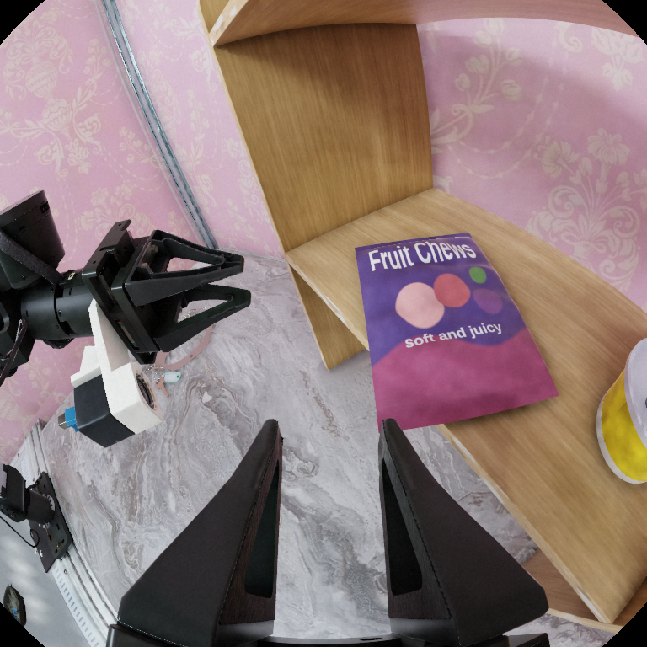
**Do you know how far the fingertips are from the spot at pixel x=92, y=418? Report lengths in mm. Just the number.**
122

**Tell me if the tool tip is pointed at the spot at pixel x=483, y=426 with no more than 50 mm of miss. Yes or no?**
No

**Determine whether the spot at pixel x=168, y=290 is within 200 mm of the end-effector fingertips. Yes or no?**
Yes

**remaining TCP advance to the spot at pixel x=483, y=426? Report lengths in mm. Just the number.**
17

